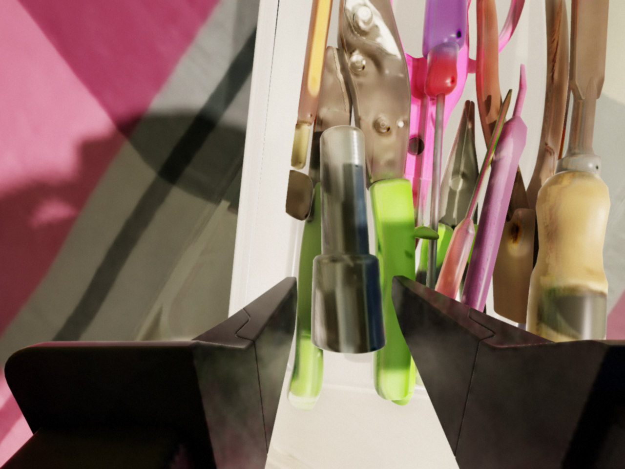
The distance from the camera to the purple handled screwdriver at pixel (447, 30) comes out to 11.8 cm.
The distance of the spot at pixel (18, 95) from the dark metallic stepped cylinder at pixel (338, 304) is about 22.3 cm.
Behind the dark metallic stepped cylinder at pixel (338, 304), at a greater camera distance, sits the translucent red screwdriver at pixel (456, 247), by 2.0 cm.
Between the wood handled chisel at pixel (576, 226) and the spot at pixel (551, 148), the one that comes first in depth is the wood handled chisel at pixel (576, 226).
